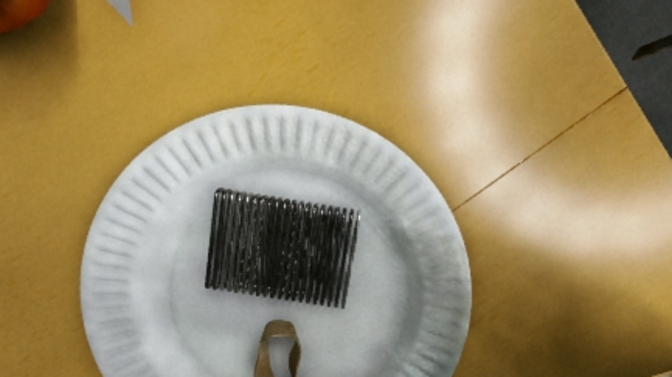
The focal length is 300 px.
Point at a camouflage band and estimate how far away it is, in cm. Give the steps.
Pixel: (280, 328)
Endpoints: (254, 364), (299, 367)
Size in pixels = sqrt((299 - 254)^2 + (367 - 364)^2) = 45 px
Real size ≈ 2.8 cm
Distance from the camera = focal length * real size / size in pixels = 300 * 2.8 / 45 = 18.7 cm
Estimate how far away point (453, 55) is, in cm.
17.4
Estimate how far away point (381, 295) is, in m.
0.189
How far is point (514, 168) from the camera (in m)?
0.182
